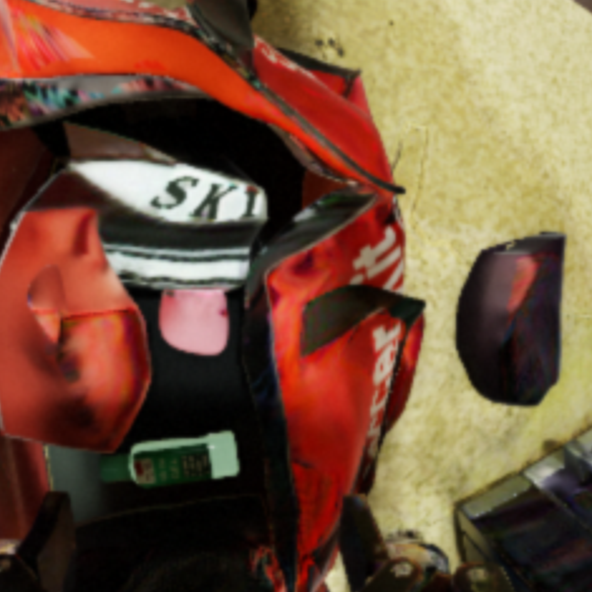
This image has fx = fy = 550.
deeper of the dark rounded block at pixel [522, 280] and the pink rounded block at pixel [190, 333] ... The dark rounded block
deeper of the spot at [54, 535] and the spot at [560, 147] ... The spot at [560, 147]
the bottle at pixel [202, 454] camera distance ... 0.44 m
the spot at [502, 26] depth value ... 0.46 m
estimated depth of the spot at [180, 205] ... 0.28 m
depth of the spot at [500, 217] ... 0.50 m
